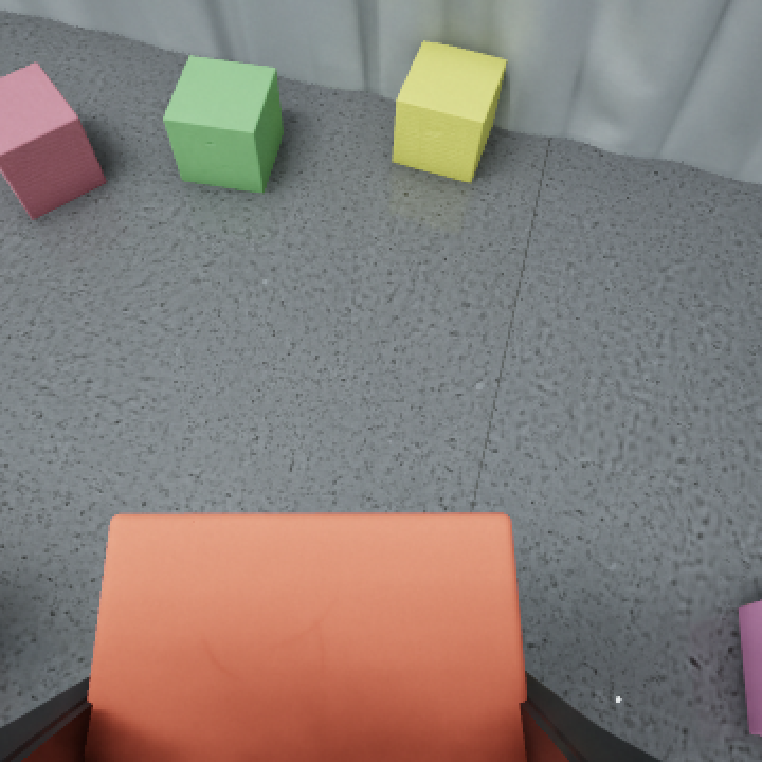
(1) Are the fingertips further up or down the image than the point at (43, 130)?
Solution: In the image, the fingertips appear further down.
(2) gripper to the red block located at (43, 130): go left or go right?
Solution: Relative to the end effector, the red block located at (43, 130) falls on the left.
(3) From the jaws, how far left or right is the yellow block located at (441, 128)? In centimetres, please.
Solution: The lateral offset of the yellow block located at (441, 128) from the gripper fingertips is 6.0 centimetres to the right.
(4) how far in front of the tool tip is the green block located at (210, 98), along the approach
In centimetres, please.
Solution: The approach-axis offset between the TCP and the green block located at (210, 98) is 36.9 centimetres.
